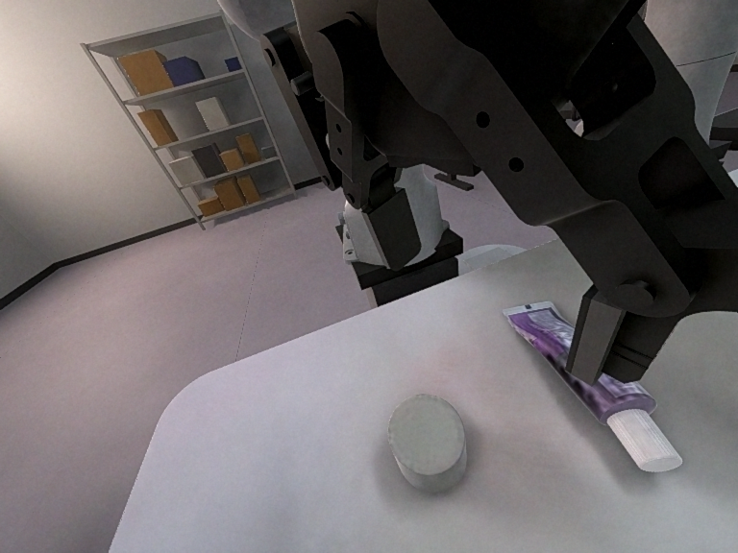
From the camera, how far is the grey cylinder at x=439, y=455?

roughly 174 mm

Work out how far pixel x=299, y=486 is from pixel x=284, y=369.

roughly 123 mm

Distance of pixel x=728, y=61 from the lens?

roughly 372 mm

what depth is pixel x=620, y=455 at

roughly 181 mm

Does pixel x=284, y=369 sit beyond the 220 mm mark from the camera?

yep

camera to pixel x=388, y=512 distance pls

roughly 186 mm

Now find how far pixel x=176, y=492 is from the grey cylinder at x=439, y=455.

roughly 231 mm

